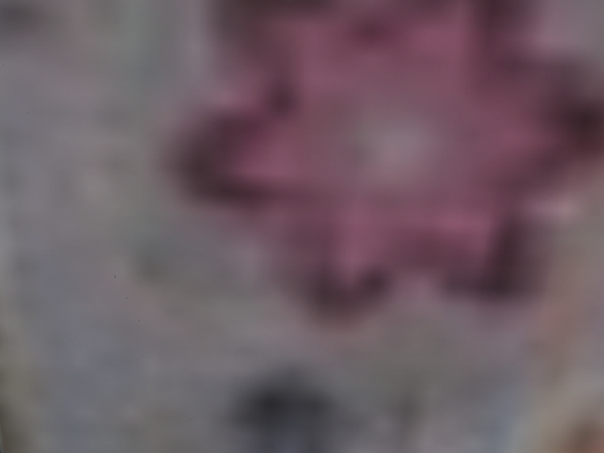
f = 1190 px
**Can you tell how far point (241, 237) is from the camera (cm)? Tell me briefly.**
Maybe 7.9cm.

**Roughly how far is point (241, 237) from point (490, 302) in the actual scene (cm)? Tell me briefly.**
I get 1.8cm.

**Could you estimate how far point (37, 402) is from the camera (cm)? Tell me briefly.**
Roughly 8.8cm from the viewpoint.

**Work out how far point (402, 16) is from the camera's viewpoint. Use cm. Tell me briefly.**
That's 6.9cm.

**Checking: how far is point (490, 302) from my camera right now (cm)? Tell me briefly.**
Roughly 8.2cm.

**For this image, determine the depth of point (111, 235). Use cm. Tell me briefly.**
Estimated at 7.9cm.

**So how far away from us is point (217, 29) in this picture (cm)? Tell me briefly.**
7.0cm from the camera.

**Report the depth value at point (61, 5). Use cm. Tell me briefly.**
It's 6.9cm away.

